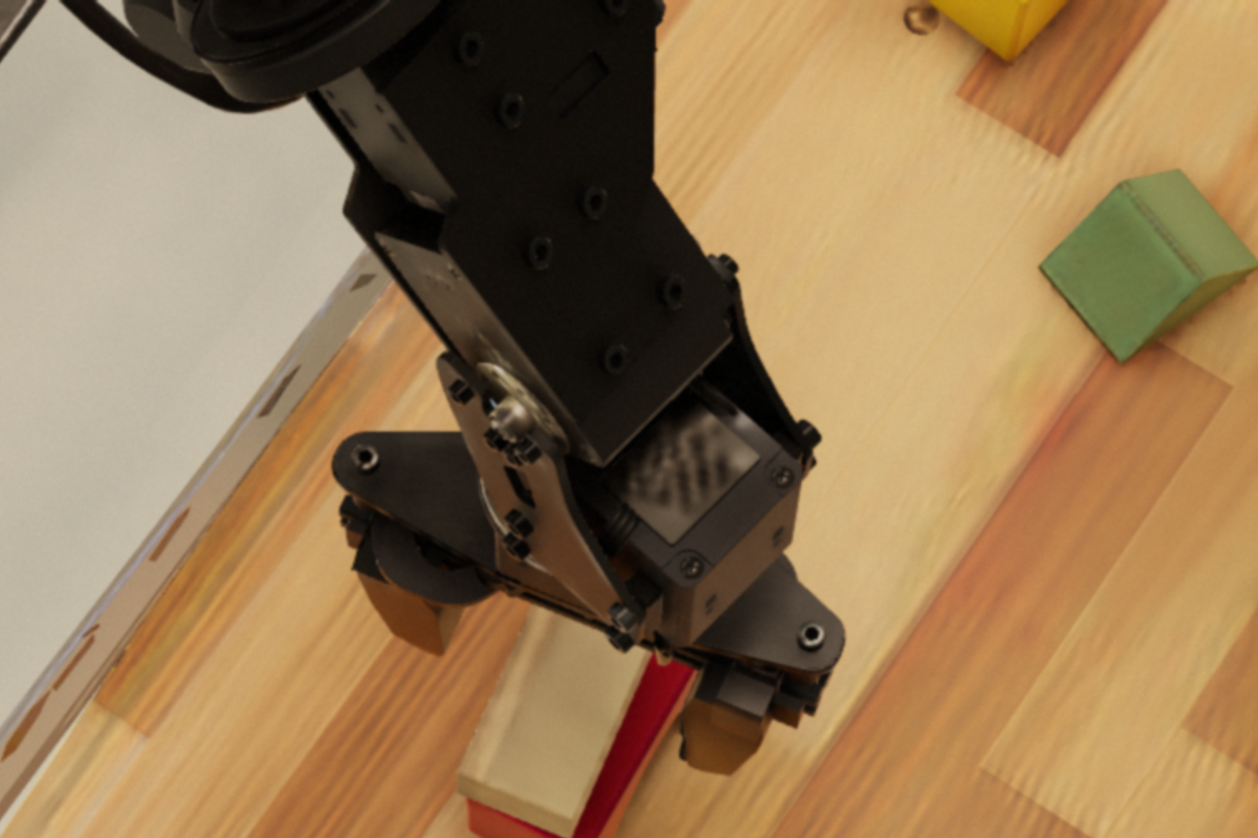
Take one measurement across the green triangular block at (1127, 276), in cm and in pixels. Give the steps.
Real size ~ 4.0 cm
Opposite edges: (1079, 317), (1212, 206)
Size in pixels = sqrt((1212 - 1079)**2 + (317 - 206)**2) = 173 px
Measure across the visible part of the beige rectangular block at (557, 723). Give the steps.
Real size ~ 2.6 cm
Opposite edges: (492, 695), (610, 747)
Size in pixels = sqrt((610 - 492)**2 + (747 - 695)**2) = 129 px
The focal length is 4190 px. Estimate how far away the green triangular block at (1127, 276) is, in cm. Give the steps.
Depth = focal length * real size / size in pixels = 4190 * 4.0 / 173 = 96.9 cm
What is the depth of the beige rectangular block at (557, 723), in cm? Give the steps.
Depth = focal length * real size / size in pixels = 4190 * 2.6 / 129 = 84.4 cm
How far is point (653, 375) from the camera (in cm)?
66.7
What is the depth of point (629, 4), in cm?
64.5
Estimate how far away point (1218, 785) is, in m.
0.89
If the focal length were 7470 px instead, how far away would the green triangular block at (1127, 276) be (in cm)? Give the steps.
Depth = focal length * real size / size in pixels = 7470 * 4.0 / 173 = 172.7 cm
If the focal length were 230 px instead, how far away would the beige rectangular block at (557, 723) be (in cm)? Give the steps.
Depth = focal length * real size / size in pixels = 230 * 2.6 / 129 = 4.6 cm
